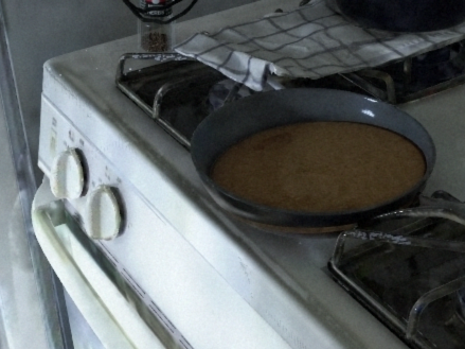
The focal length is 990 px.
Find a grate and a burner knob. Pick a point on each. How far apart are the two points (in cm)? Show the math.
Grate: at (407, 74), depth: about 98.7 cm
Burner knob: at (102, 202), depth: about 95.1 cm
Gap across the image: about 32.5 cm
Depth gap = 98.7 - 95.1 = 3.6 cm
Straight-line distance = sqrt(gap across the image^2 + depth gap^2) = sqrt(32.5^2 + 3.6^2) = 32.7 cm
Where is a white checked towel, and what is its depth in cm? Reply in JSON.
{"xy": [264, 40], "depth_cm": 102.4}
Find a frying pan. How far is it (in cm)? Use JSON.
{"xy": [291, 104], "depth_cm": 92.0}
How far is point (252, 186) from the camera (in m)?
0.82
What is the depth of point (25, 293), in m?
1.27
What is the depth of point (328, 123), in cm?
91.1
